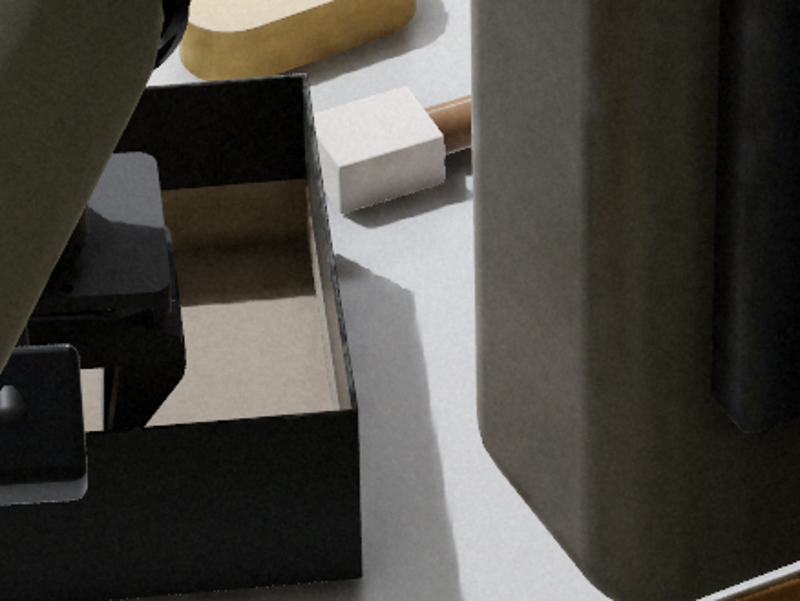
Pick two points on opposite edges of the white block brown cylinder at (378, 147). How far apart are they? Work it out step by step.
Real size ≈ 3.6 cm
Edges: (364, 98), (394, 198)
Size in pixels = √((394 - 364)² + (198 - 98)²) = 104 px
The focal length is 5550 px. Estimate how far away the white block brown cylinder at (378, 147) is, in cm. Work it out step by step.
Distance from the camera = focal length · real size / size in pixels = 5550 · 3.6 / 104 = 192.1 cm
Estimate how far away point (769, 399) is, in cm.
135.3
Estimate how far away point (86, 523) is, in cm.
167.3
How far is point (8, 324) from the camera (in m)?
1.19
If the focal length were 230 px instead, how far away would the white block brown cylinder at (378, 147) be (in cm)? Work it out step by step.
Distance from the camera = focal length · real size / size in pixels = 230 · 3.6 / 104 = 8.0 cm
